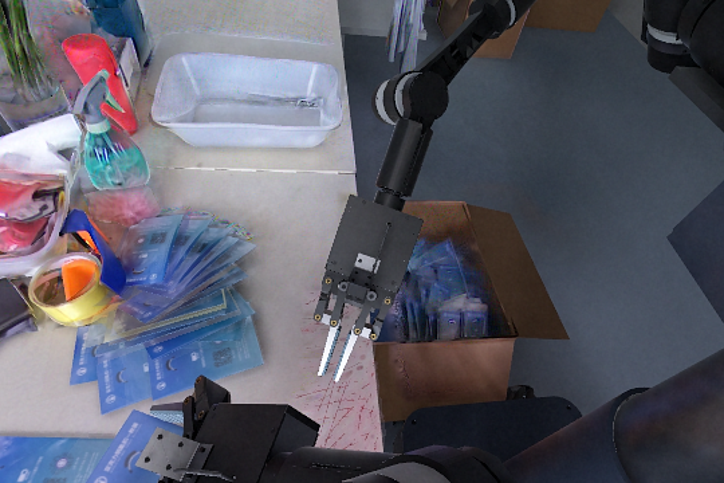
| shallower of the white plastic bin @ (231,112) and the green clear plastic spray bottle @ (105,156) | the green clear plastic spray bottle |
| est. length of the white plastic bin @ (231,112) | 336 mm |
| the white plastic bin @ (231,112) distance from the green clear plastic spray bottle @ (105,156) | 295 mm |
